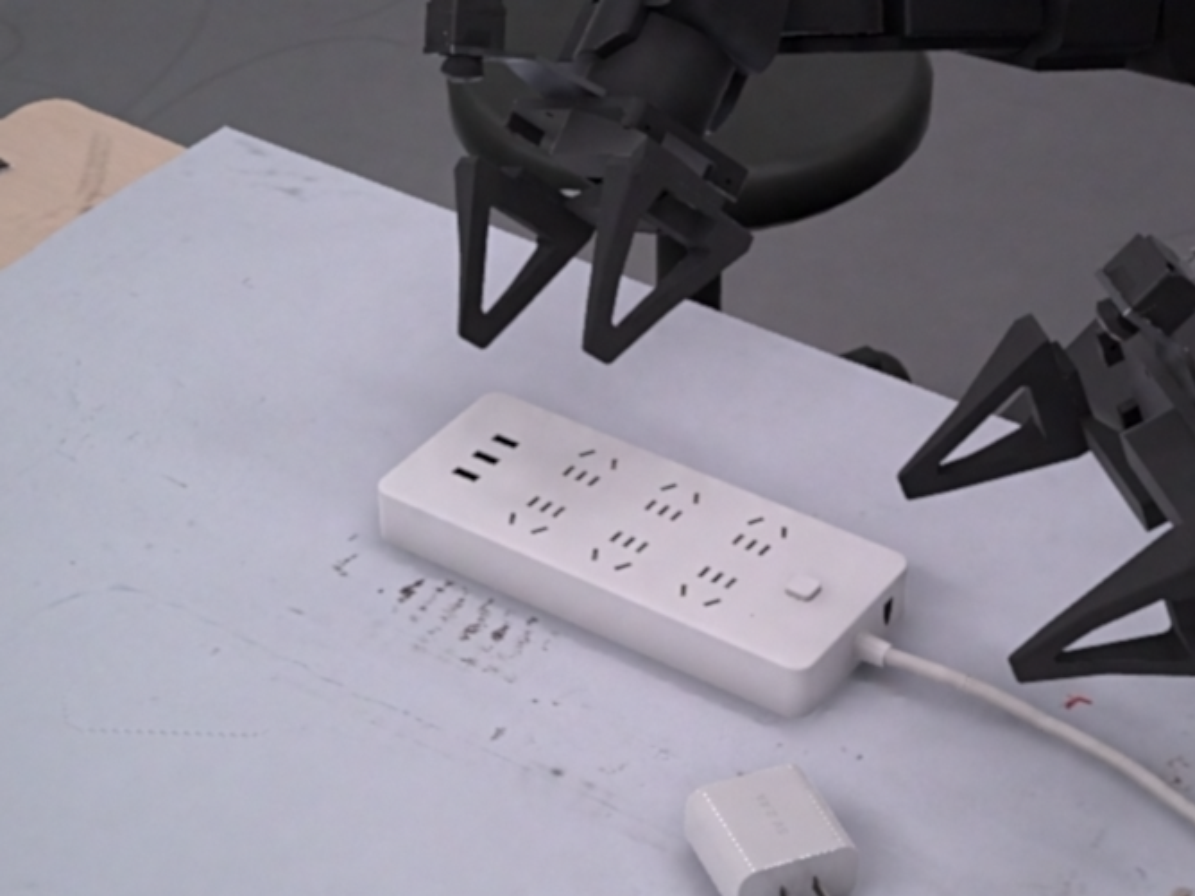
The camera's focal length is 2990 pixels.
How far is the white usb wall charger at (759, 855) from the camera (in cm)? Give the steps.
Real span ≈ 5.0 cm
Edges: (715, 883), (831, 812)
Span in pixels = sqrt((831 - 715)^2 + (883 - 812)^2) = 136 px
Depth = focal length * real span / span in pixels = 2990 * 5.0 / 136 = 109.9 cm
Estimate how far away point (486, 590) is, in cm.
124.0
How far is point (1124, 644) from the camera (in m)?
1.069
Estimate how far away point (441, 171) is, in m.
2.674
